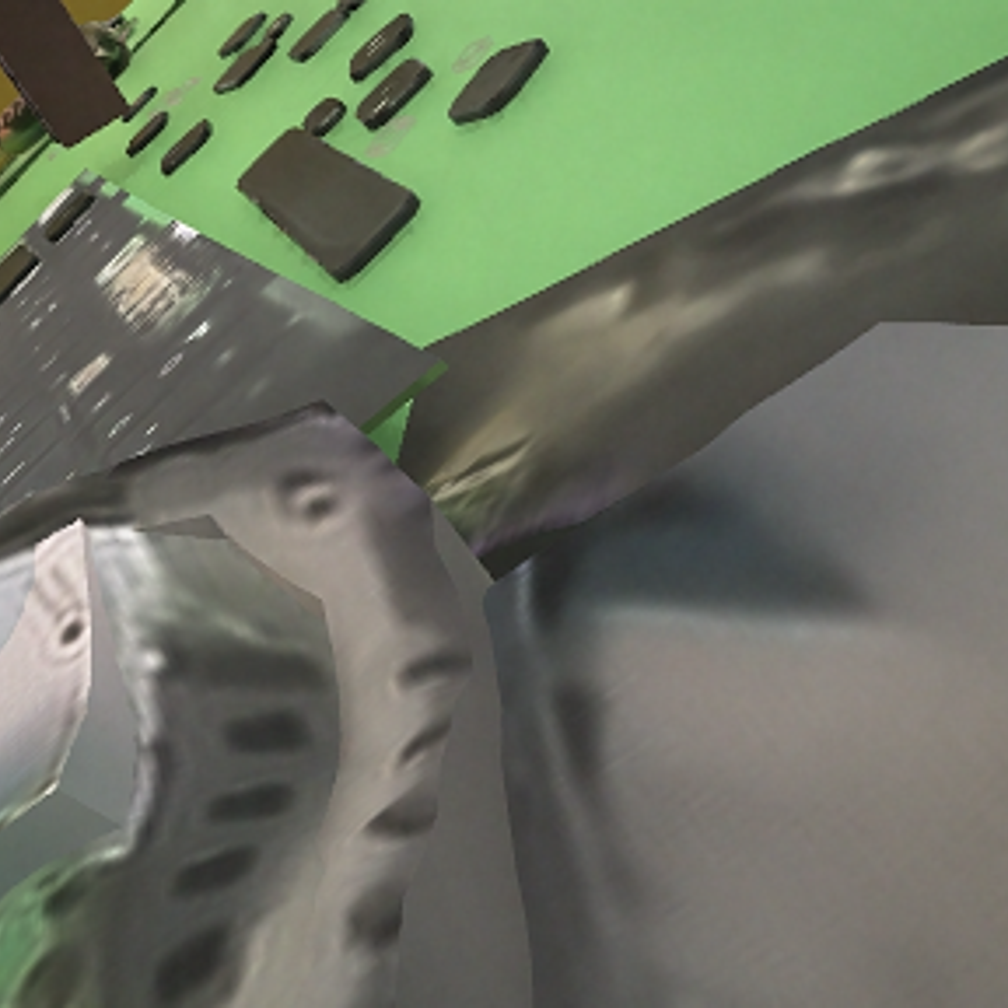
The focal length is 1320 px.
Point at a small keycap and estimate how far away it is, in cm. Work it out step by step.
Location: (488, 92)
Endpoints: (455, 125), (542, 38)
Size in pixels = sqrt((542 - 455)^2 + (125 - 38)^2) = 123 px
True size: about 1.9 cm
Distance = focal length * true size / size in pixels = 1320 * 1.9 / 123 = 20.4 cm
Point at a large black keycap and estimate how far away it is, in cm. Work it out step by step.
Location: (344, 211)
Endpoints: (288, 237), (359, 161)
Size in pixels = sqrt((359 - 288)^2 + (237 - 161)^2) = 104 px
True size: about 1.8 cm
Distance = focal length * true size / size in pixels = 1320 * 1.8 / 104 = 22.8 cm
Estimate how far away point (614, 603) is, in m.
0.085
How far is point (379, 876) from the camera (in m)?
0.067
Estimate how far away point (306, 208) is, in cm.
22.7
